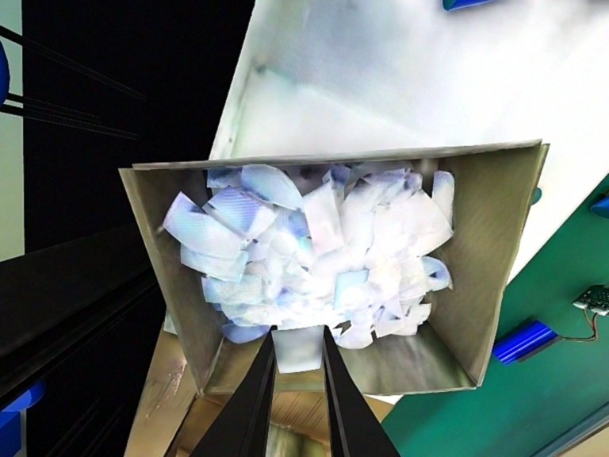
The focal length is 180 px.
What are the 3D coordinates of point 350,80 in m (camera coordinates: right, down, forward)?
(0.036, -0.117, 0.140)

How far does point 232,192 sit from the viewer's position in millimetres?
110

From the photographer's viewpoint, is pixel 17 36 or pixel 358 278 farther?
pixel 17 36

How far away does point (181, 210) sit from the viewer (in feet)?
0.345

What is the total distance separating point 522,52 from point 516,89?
0.024 metres

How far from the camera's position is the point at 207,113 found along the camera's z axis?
2.614 feet

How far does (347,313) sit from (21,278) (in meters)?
0.367

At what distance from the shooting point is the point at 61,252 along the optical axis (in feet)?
0.809

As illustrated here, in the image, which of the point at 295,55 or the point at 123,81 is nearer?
the point at 295,55

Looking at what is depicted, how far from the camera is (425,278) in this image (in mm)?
156

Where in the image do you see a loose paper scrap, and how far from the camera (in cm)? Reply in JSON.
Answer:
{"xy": [389, 216], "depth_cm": 13.3}

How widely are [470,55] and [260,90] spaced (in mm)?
164

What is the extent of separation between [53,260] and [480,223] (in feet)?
1.539

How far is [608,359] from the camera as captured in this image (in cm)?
25.1

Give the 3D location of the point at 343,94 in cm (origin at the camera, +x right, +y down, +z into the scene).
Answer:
(3.2, -10.8, 14.3)

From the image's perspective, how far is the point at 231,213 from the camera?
0.113 meters

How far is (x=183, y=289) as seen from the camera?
0.127m

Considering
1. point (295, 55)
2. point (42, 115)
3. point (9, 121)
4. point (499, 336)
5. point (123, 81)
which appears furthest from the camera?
point (9, 121)
